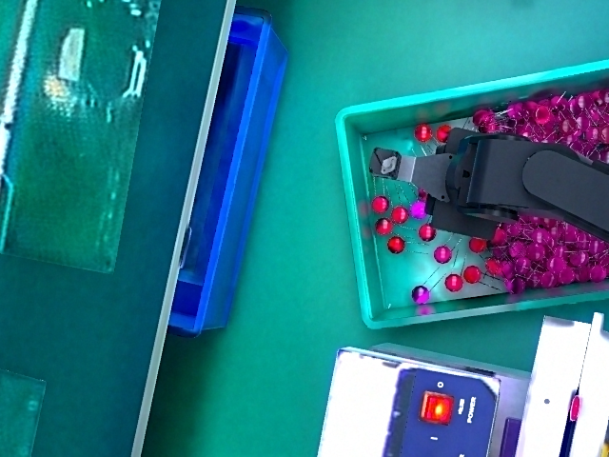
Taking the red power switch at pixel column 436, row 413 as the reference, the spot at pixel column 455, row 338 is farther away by twenty-nine centimetres.
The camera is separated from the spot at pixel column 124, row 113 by seventy-seven centimetres.
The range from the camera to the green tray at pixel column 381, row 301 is one hundred centimetres.
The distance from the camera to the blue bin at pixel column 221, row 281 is ninety-nine centimetres.
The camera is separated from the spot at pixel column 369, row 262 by ninety-nine centimetres.
